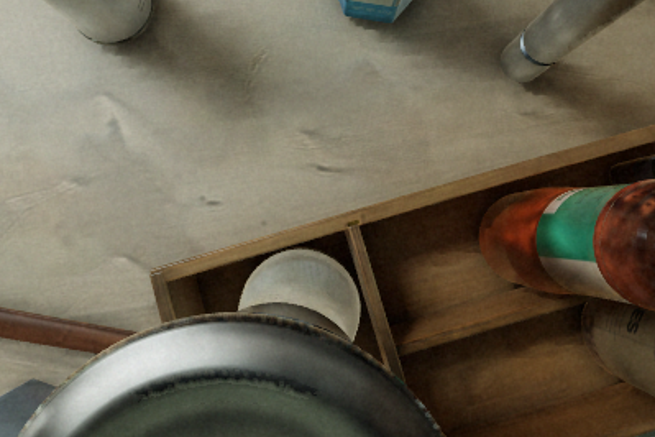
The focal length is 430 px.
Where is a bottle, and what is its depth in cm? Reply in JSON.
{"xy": [578, 245], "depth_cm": 15.3}
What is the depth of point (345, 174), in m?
0.257
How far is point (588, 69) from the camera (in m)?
0.261
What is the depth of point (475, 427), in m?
0.235
